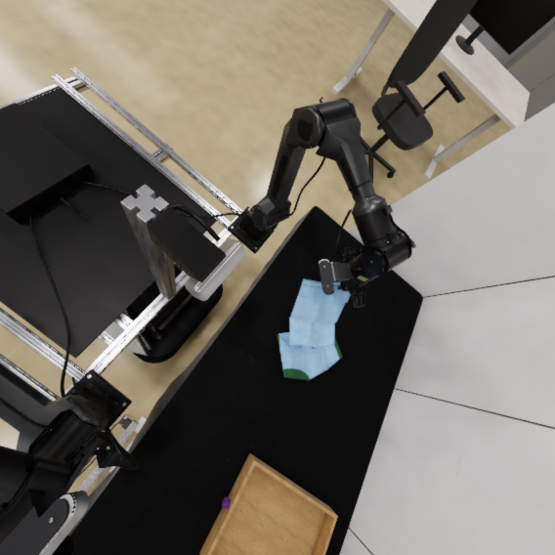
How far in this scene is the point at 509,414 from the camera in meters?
0.598

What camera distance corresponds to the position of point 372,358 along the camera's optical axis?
0.865 m

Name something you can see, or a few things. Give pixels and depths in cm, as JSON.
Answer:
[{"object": "box", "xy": [286, 546], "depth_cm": 62.9}]

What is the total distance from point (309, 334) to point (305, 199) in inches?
54.68

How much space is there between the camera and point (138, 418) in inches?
44.55

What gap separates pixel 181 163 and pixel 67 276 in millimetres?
464

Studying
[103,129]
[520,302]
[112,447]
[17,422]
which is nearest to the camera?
[112,447]

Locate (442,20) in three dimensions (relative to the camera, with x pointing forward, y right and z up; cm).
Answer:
(135.2, 95.2, 152.7)

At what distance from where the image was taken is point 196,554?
0.557 meters

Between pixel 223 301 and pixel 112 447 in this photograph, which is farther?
pixel 223 301

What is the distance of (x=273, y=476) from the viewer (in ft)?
2.028

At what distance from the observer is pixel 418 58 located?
153.7cm

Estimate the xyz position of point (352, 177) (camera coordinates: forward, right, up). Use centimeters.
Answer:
(38.5, 11.9, 16.9)

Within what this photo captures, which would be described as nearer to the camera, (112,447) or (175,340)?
(112,447)

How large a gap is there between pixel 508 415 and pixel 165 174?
1.102 m

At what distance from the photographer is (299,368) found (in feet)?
2.427

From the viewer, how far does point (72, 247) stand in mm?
573

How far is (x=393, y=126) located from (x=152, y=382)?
2.263m
